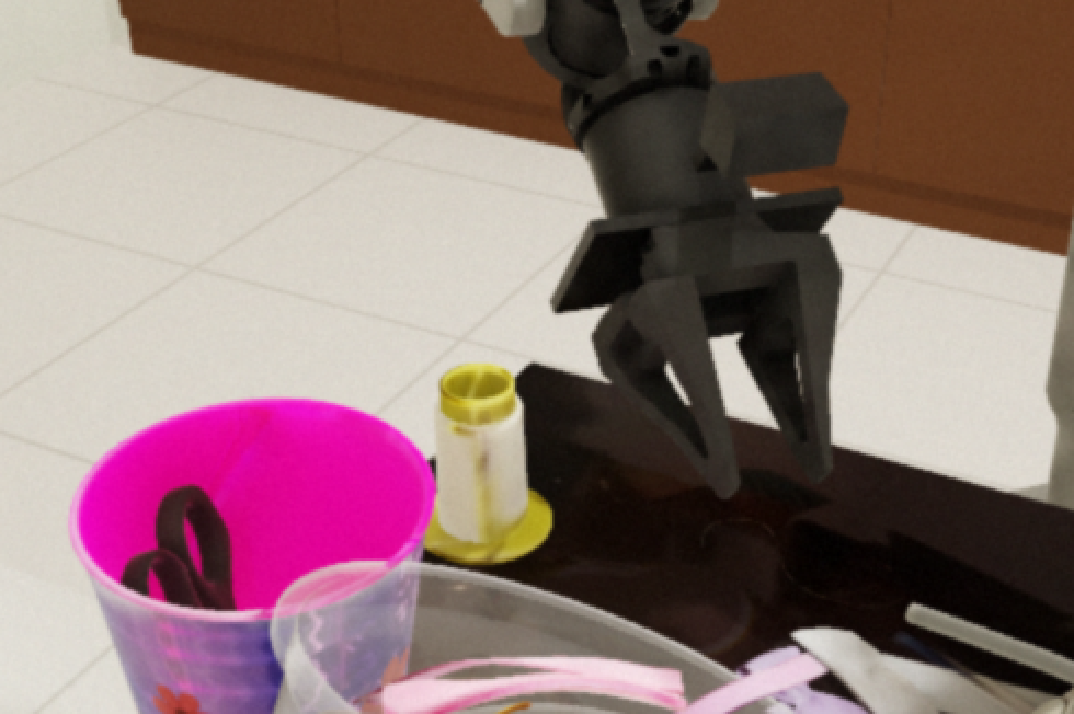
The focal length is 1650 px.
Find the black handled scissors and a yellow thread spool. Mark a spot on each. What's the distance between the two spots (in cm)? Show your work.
Black handled scissors: pixel (215, 533), depth ~ 49.0 cm
Yellow thread spool: pixel (489, 412), depth ~ 64.4 cm
Difference in the image plane ~ 7.2 cm
Depth difference = 64.4 - 49.0 = 15.4 cm
Total distance = sqrt(difference in the image plane**2 + depth difference**2) = sqrt(7.2**2 + 15.4**2) = 17.0 cm
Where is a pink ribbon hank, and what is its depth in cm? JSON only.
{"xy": [406, 710], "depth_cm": 39.4}
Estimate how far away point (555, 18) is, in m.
0.659
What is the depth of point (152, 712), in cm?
45.1
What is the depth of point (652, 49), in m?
0.625
